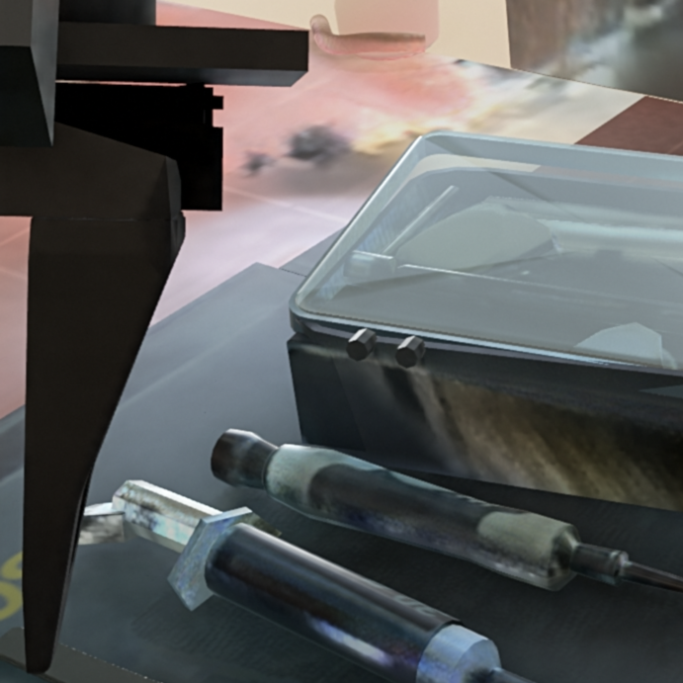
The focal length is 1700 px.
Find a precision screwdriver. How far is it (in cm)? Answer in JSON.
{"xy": [347, 505], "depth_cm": 41.4}
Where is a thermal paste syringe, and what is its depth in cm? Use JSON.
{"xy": [469, 680], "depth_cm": 35.4}
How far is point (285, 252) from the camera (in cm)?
223.4
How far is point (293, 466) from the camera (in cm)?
42.2
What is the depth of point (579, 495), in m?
0.428
